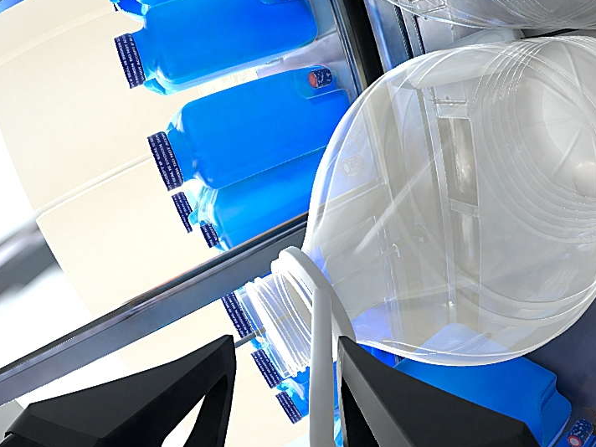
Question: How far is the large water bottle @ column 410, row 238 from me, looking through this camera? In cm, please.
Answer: ~11.4 centimeters.

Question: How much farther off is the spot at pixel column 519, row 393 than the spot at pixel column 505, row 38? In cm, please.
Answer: ~13.9 centimeters.

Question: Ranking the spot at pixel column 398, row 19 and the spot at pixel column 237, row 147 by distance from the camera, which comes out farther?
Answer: The spot at pixel column 237, row 147.

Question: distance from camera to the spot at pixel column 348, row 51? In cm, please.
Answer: ~54.8 centimeters.

